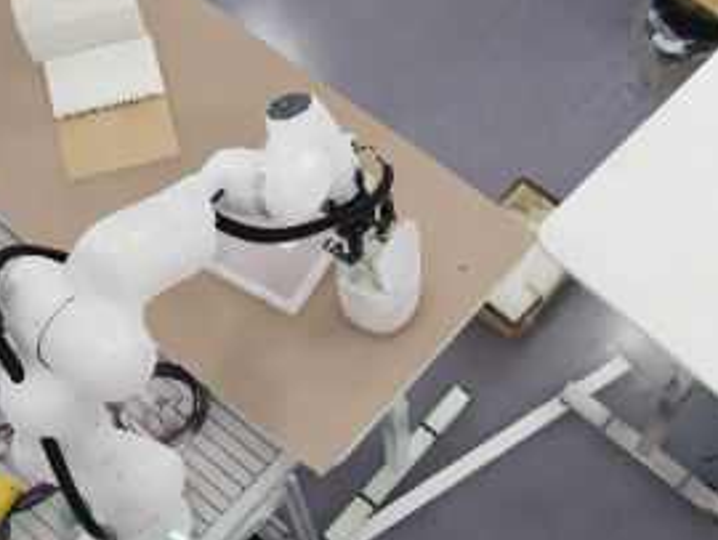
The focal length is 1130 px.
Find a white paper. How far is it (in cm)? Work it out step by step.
Pixel: (97, 17)
Edge pixels: (18, 30), (135, 1)
Size in pixels = √((135 - 18)² + (30 - 1)²) = 121 px
True size ≈ 21.1 cm
Depth = focal length × true size / size in pixels = 1130 × 21.1 / 121 = 197.0 cm
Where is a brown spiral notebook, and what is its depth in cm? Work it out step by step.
Pixel: (105, 121)
Edge pixels: (56, 120), (164, 95)
Size in pixels = √((164 - 56)² + (120 - 95)²) = 111 px
True size ≈ 20.8 cm
Depth = focal length × true size / size in pixels = 1130 × 20.8 / 111 = 211.7 cm
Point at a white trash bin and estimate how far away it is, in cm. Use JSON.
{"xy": [397, 262], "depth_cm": 182.3}
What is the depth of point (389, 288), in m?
1.83
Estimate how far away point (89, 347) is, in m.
1.33
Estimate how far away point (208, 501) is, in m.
2.02
